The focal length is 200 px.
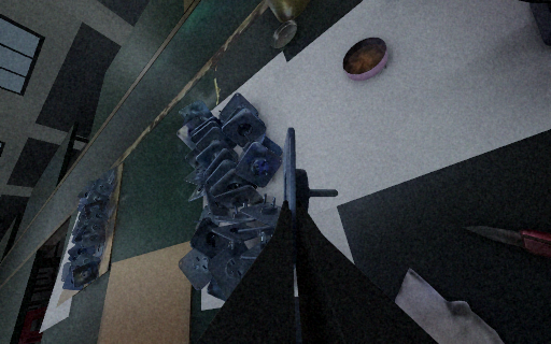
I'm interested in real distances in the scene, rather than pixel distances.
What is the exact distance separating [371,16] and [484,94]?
20.9cm

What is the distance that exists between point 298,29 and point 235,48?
0.21 m

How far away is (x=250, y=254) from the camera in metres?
0.27

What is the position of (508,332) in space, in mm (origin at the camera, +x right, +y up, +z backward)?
(196, -135, -168)

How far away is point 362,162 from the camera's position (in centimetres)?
27.2

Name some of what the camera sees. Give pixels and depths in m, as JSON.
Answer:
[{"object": "blue square cover plate", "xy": [262, 168], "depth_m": 0.333}, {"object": "blue-grey square plates", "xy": [94, 223], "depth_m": 0.744}]

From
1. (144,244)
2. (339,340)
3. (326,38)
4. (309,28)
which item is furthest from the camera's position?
(144,244)

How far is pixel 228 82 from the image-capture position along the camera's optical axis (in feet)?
1.72

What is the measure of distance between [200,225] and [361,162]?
27.8 centimetres

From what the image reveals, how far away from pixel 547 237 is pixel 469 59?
7.69 inches

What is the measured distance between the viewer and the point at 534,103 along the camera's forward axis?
0.19 metres

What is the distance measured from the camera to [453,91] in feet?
0.76

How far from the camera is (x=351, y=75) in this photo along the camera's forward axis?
30.1cm

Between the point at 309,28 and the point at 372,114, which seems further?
the point at 309,28

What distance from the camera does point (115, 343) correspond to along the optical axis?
0.51m

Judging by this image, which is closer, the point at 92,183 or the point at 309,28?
the point at 309,28

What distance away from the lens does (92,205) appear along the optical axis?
786mm

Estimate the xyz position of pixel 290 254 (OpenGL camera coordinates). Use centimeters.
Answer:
(0.4, -2.5, -6.1)
